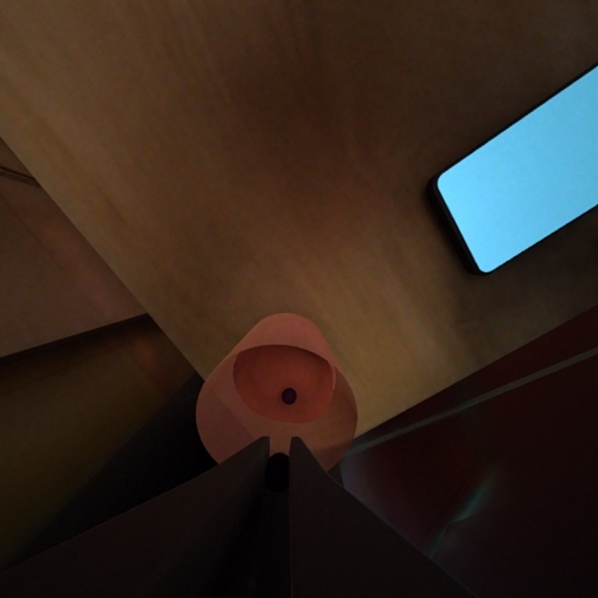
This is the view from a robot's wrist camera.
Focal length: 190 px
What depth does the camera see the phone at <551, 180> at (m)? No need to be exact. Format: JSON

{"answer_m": 0.11}

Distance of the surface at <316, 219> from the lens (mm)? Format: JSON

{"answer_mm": 124}

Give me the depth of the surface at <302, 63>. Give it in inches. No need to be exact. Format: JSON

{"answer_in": 4}

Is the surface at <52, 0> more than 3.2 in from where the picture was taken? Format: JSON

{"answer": true}

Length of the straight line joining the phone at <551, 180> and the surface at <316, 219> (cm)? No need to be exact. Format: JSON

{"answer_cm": 14}

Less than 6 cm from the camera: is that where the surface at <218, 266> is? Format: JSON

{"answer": false}

